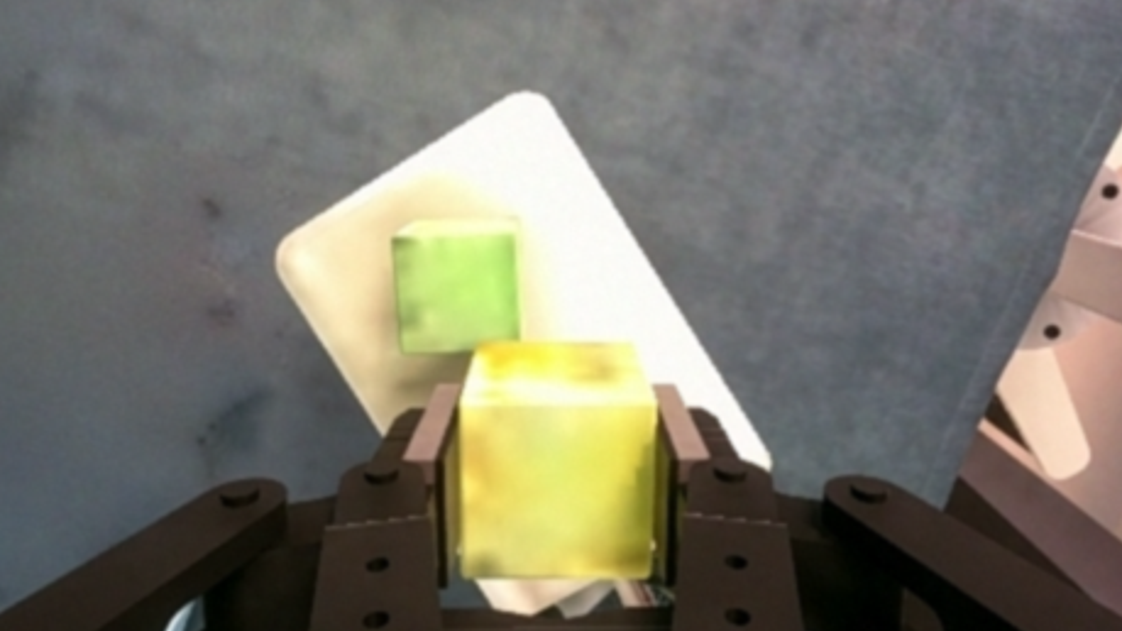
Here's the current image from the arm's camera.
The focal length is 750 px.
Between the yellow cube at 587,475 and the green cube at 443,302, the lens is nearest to the yellow cube.
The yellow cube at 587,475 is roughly 0.034 meters across.
